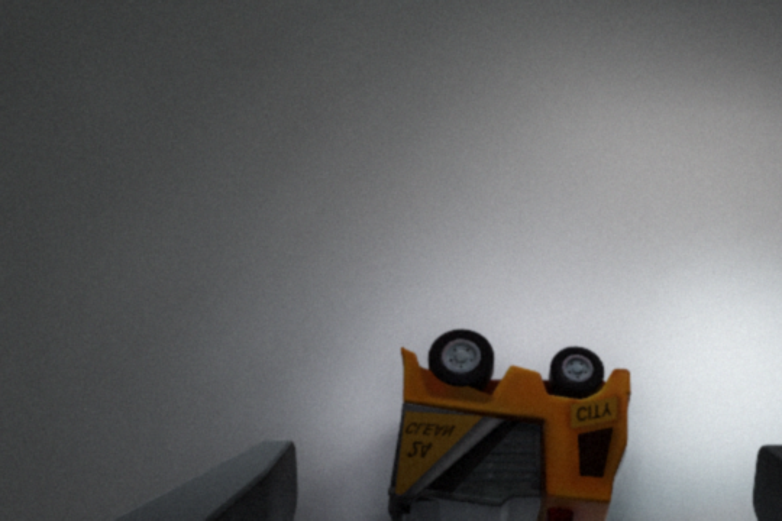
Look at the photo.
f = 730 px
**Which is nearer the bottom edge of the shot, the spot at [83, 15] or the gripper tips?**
The gripper tips are closer to the bottom edge than the spot at [83, 15].

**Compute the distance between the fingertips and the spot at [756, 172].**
Something like 5.5 in.

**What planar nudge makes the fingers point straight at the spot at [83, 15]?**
Just 5.8 in left and 3.2 in up.

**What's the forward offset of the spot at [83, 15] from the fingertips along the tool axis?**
Approximately 7.1 in.

